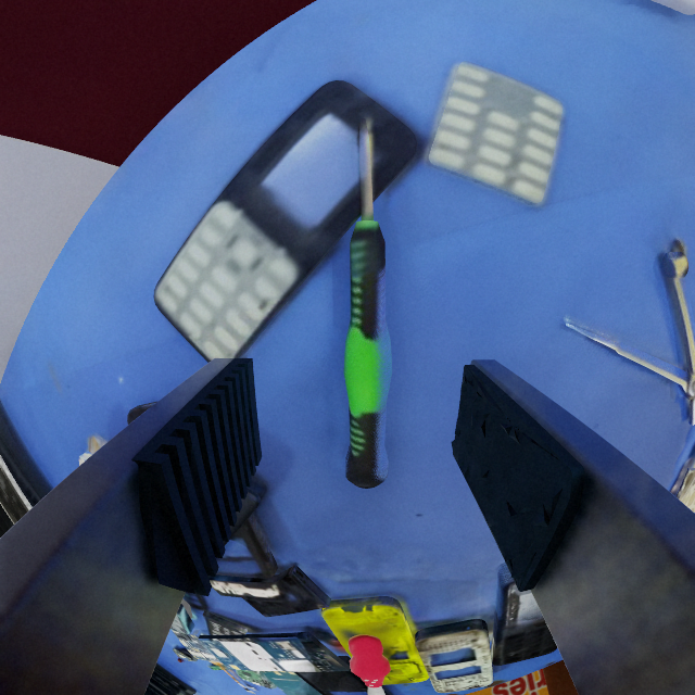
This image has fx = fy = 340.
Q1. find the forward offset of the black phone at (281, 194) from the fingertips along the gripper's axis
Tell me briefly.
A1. 5.2 centimetres.

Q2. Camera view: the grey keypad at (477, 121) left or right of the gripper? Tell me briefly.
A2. Right for the grey keypad at (477, 121).

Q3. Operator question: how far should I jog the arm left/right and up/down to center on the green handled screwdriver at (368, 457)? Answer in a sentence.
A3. Translate 0.6 centimetres to the right and 3.4 centimetres down.

